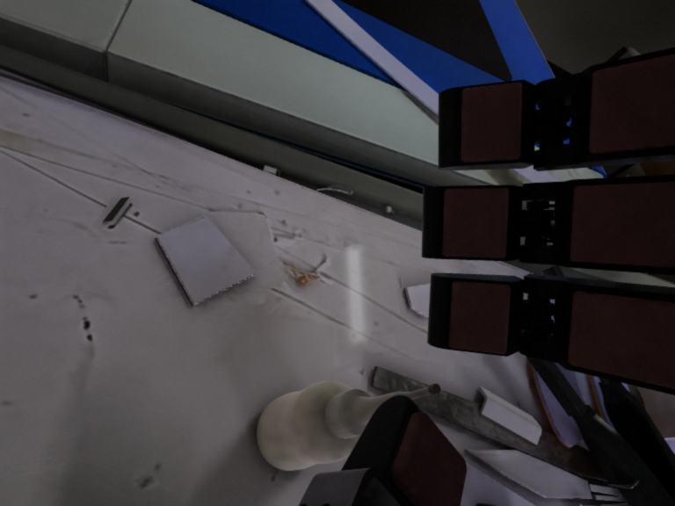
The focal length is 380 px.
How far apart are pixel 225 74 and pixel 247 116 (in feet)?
0.159

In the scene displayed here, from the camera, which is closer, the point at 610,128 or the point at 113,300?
the point at 610,128

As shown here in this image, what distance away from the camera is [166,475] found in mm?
185

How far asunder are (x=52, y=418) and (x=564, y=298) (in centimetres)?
22.2

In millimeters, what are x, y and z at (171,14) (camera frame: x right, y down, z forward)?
(-186, -267, 428)

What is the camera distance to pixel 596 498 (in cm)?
28.6

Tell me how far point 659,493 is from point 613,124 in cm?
30.5

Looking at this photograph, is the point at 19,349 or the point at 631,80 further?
the point at 19,349

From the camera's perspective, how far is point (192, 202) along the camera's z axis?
0.260 meters

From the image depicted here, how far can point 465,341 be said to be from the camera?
0.433ft

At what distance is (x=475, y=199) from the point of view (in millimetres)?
130

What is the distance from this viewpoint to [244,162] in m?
0.300

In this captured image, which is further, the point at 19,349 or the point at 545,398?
the point at 545,398

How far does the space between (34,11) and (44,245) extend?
28.1 cm

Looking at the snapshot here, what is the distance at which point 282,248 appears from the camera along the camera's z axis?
27.5 centimetres

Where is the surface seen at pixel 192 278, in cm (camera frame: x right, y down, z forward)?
(-8.8, 1.6, 23.2)

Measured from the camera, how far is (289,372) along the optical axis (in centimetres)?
23.5
